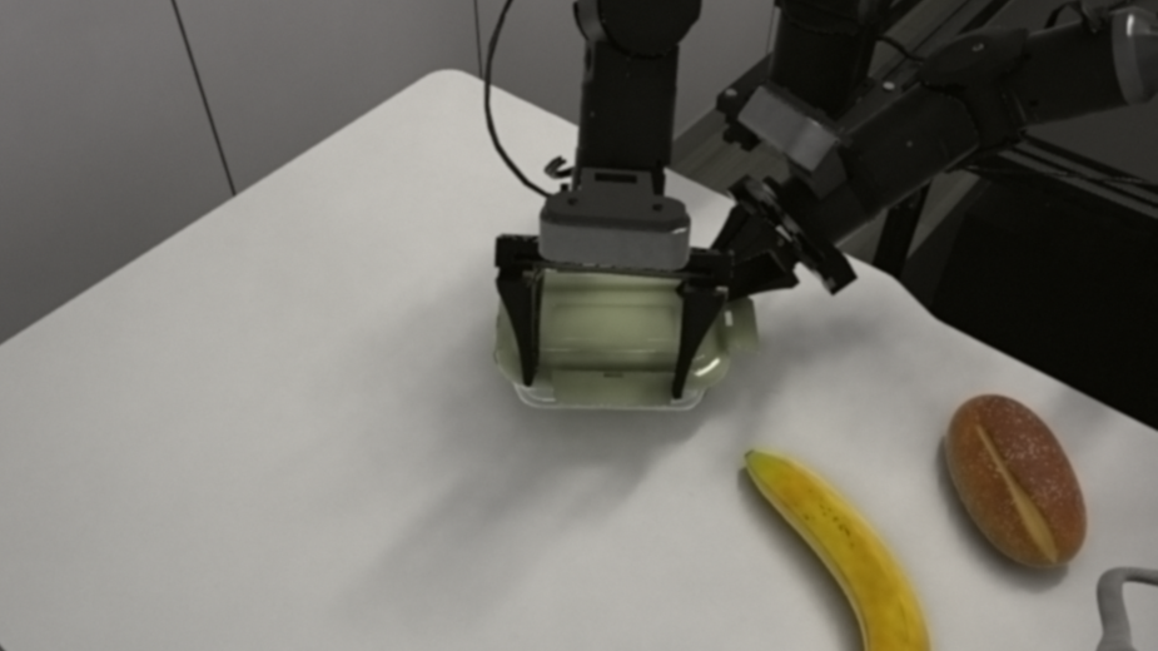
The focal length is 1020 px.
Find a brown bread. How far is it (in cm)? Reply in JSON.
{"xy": [1015, 443], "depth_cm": 61.9}
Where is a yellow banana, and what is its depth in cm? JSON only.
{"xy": [803, 500], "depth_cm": 62.2}
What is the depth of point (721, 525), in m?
0.647
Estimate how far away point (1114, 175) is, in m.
1.190
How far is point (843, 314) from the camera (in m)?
0.763
